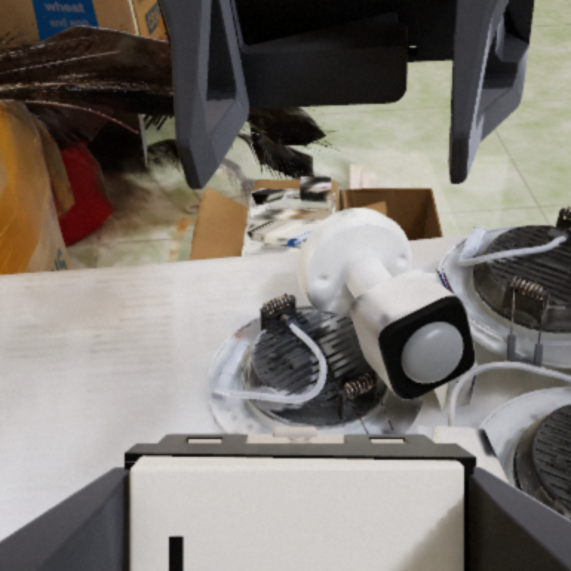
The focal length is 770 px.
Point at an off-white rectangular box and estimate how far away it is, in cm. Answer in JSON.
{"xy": [310, 539], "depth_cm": 9.0}
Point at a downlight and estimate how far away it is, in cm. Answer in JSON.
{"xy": [553, 303], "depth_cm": 39.1}
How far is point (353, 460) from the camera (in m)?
0.093
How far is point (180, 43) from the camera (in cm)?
18.8
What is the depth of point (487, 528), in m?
0.085
